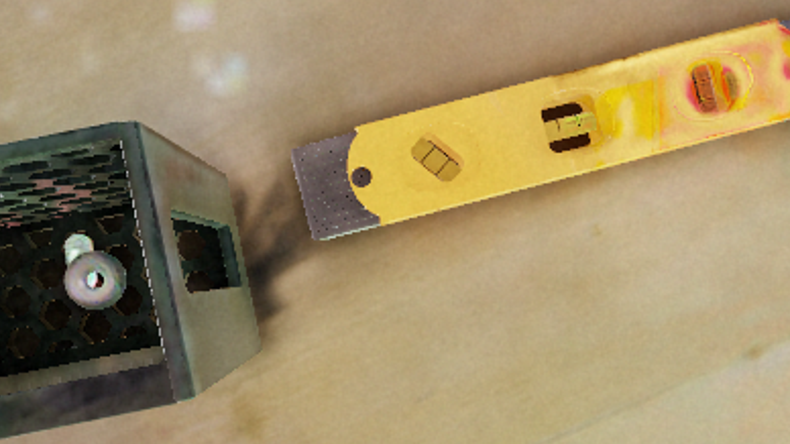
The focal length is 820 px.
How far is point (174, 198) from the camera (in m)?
0.25
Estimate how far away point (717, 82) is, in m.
0.34
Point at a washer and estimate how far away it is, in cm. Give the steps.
Position in the image: (92, 298)
Opposite edges: (65, 280), (126, 280)
Apparent span = 126 - 65 = 61 px
Real span: about 2.4 cm
Distance = focal length * real span / apparent span = 820 * 2.4 / 61 = 32.3 cm
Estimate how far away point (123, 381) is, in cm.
22.2
